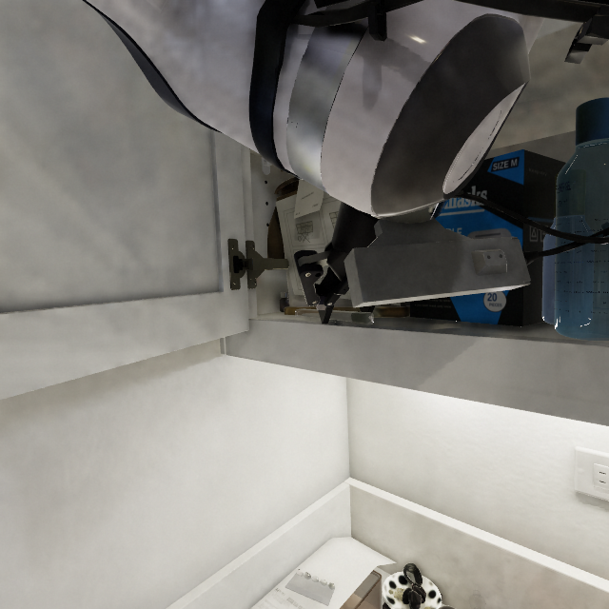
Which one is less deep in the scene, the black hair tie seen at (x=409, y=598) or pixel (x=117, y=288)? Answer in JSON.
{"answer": "pixel (x=117, y=288)"}
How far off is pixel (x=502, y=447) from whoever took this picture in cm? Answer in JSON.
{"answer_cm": 61.0}
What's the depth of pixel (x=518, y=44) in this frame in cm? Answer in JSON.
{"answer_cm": 15.8}
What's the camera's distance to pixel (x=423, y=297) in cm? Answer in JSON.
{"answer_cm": 26.4}
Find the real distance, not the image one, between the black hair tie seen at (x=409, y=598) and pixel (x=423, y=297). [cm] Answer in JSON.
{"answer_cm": 63.0}
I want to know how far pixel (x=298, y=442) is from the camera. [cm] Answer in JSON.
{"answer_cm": 70.4}
